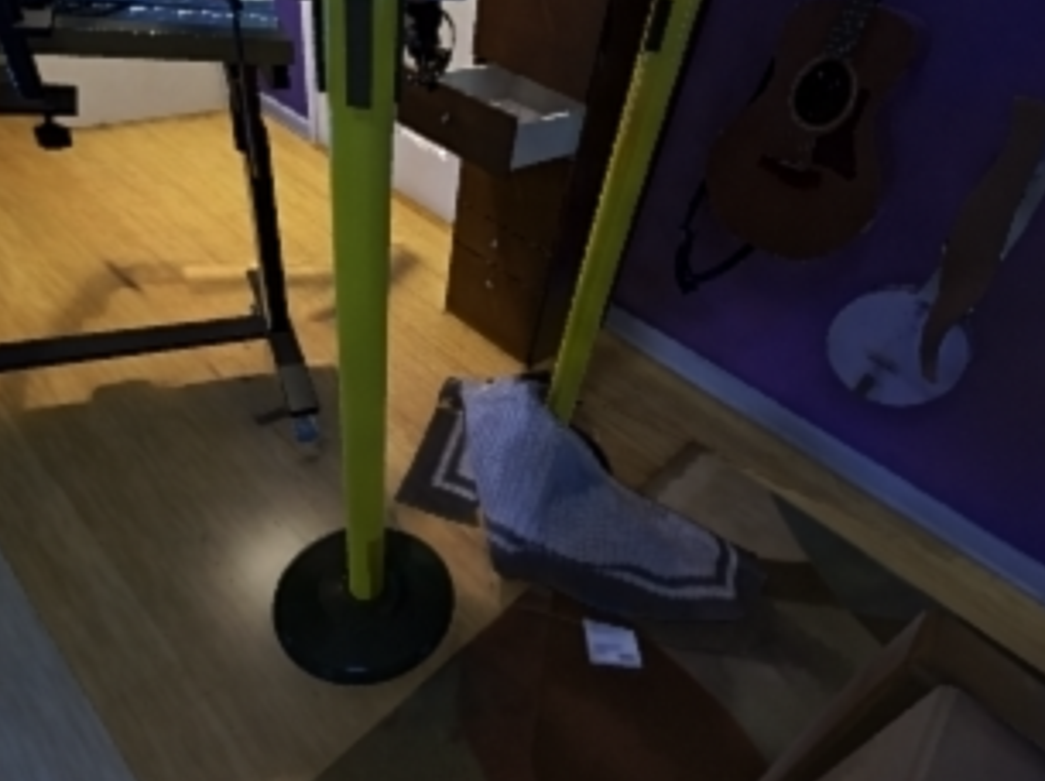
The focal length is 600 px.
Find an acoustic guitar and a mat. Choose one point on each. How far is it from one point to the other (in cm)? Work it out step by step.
Acoustic guitar: pixel (796, 176), depth ≈ 129.7 cm
Mat: pixel (505, 426), depth ≈ 131.4 cm
Offset across the image ≈ 82.8 cm
Depth offset = 131.4 − 129.7 = 1.7 cm
Straight-line distance = √(offset across the image² + depth offset²) = √(82.8² + 1.7²) = 82.8 cm
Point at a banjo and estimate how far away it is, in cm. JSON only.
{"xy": [909, 347], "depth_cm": 134.8}
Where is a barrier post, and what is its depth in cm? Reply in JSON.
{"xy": [392, 594], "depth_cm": 116.0}
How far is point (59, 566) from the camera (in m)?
1.166
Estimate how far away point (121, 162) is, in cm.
233.2
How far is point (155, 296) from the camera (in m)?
1.790
